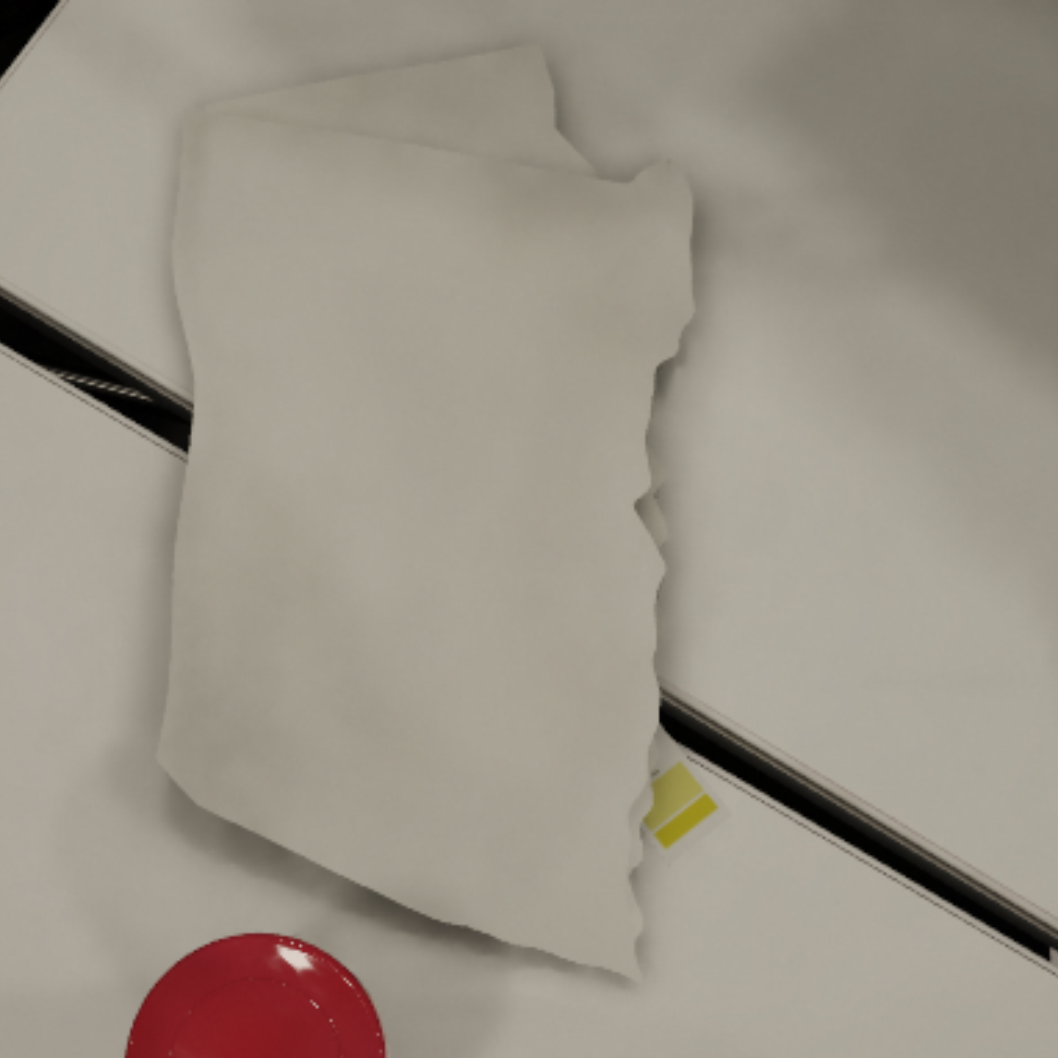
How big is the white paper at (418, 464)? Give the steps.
Actual span ≈ 23.1 cm
Endpoints: (384, 894), (450, 61)
Span in pixels = √((450 - 384)² + (894 - 61)²) = 836 px
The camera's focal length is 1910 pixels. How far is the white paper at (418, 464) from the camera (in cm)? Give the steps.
Depth = focal length · actual span / span in pixels = 1910 · 23.1 / 836 = 52.8 cm
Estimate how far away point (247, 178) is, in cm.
52.7
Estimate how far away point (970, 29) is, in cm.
55.7
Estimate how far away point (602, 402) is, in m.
0.505
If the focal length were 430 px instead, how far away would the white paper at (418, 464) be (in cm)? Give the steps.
Depth = focal length · actual span / span in pixels = 430 · 23.1 / 836 = 11.9 cm
